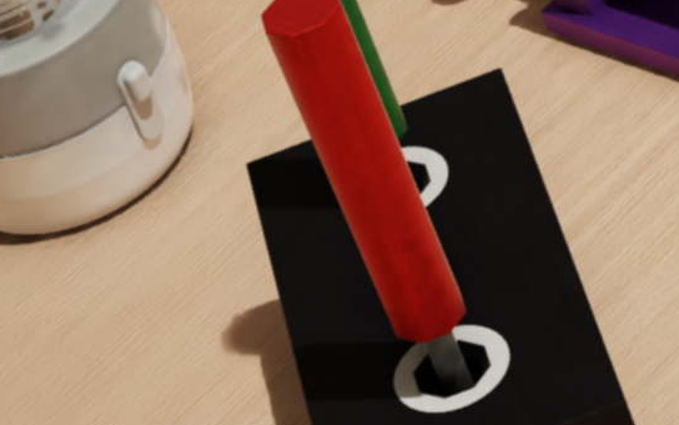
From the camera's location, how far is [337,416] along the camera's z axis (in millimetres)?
522

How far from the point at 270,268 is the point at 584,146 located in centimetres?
6.6

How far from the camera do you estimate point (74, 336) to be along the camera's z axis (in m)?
0.623

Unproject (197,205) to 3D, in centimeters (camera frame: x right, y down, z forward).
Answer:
(-2.9, -0.1, 64.2)

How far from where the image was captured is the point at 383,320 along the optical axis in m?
0.537

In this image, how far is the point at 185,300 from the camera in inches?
24.44

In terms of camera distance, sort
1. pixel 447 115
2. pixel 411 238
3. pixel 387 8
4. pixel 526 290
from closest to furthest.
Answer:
pixel 411 238
pixel 526 290
pixel 447 115
pixel 387 8

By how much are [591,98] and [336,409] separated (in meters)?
0.127

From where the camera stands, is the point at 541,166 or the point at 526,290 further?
the point at 541,166

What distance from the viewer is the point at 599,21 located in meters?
0.634

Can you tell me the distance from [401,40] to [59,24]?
0.077 metres

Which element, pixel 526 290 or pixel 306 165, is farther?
pixel 306 165

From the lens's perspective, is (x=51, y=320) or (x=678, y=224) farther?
(x=51, y=320)

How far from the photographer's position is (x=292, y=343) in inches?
21.26

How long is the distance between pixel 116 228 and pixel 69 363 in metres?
0.039

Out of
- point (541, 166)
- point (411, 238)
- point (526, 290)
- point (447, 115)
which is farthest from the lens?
point (541, 166)

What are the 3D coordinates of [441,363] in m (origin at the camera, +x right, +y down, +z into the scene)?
(0.017, 0.025, 0.518)

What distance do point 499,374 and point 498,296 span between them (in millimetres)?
19

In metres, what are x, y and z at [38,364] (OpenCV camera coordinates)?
(-0.059, 0.030, 0.621)

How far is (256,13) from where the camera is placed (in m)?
0.687

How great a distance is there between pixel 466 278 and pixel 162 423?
84mm

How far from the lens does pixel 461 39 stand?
2.151 ft

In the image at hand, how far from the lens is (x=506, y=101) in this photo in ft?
1.872
